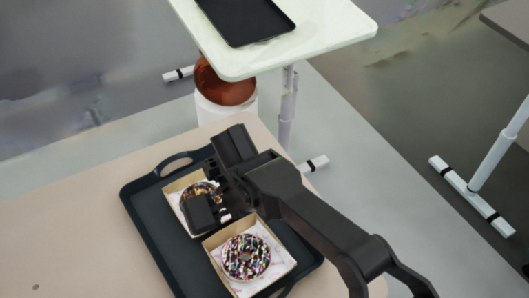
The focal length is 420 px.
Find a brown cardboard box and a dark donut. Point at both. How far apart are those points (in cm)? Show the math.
Brown cardboard box: at (215, 240), depth ≈ 85.8 cm
Dark donut: at (229, 261), depth ≈ 81.1 cm
Offset across the image ≈ 4.3 cm
Depth offset = 85.8 − 81.1 = 4.7 cm
Straight-line distance = √(offset across the image² + depth offset²) = √(4.3² + 4.7²) = 6.4 cm
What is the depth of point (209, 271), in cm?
83.7
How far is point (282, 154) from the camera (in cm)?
103.7
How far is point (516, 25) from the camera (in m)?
1.439
